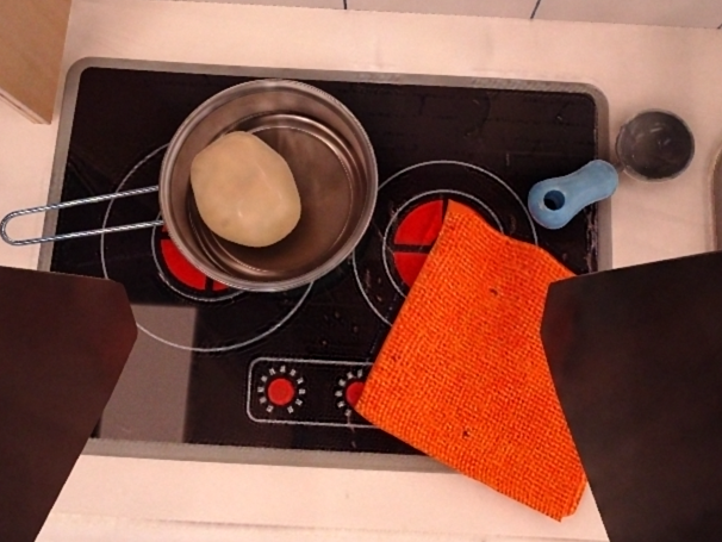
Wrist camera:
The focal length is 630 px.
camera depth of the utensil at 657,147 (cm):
31.5
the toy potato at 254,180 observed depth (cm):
27.6
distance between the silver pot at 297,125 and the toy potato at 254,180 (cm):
5.6
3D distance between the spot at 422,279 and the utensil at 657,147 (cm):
13.9
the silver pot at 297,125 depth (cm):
31.8
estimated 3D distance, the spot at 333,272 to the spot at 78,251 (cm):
12.4
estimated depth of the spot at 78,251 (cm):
31.4
